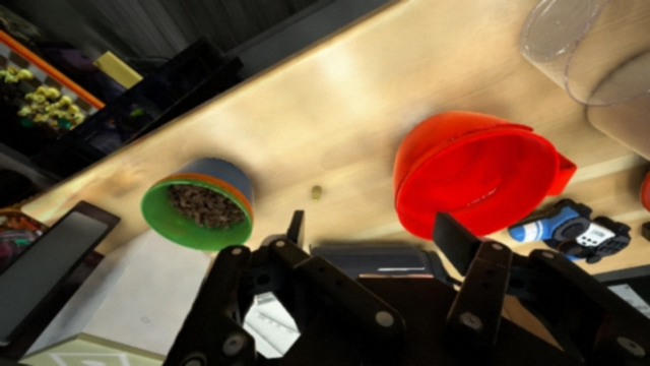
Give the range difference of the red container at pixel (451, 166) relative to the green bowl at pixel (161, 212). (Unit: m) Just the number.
-0.038
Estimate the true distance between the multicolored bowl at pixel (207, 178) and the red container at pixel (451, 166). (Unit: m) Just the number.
0.253
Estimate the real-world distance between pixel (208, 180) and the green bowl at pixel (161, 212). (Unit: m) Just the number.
0.098
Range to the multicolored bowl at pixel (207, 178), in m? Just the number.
0.237
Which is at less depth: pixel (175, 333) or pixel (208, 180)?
pixel (208, 180)
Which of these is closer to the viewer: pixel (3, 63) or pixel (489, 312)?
pixel (489, 312)
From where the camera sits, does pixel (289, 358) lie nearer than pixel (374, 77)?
Yes
